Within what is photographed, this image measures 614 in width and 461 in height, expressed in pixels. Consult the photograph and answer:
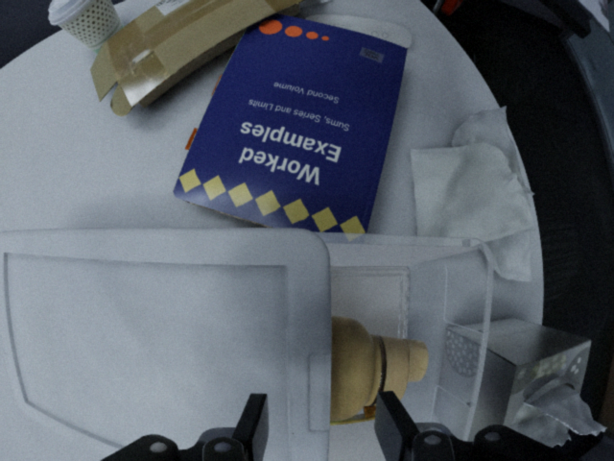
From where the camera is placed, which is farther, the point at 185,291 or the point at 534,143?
the point at 534,143

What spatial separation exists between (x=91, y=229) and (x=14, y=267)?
12.9 centimetres

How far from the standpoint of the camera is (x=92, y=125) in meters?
0.295

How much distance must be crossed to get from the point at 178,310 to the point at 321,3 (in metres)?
0.417

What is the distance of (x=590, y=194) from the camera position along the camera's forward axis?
1.051 meters

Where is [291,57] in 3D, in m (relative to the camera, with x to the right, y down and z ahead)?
(-0.017, -0.181, 0.259)

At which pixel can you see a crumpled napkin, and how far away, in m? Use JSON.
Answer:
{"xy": [475, 126], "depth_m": 0.271}

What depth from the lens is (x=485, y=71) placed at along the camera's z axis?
3.574 feet

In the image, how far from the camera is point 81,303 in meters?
0.162

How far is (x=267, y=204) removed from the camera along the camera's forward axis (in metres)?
0.245

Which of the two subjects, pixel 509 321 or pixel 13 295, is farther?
pixel 509 321

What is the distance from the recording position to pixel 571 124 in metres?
1.084

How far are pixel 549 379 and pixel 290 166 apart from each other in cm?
29.7

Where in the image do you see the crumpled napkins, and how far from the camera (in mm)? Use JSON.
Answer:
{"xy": [469, 208], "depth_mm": 257}

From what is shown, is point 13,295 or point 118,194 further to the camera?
point 118,194

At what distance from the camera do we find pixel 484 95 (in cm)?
30.6

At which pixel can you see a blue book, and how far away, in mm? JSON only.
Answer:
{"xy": [317, 99], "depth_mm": 254}

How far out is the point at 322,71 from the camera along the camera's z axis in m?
0.258

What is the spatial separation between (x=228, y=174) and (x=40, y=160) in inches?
13.69

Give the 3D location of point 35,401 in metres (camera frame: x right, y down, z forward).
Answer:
(-0.276, 0.174, 0.153)
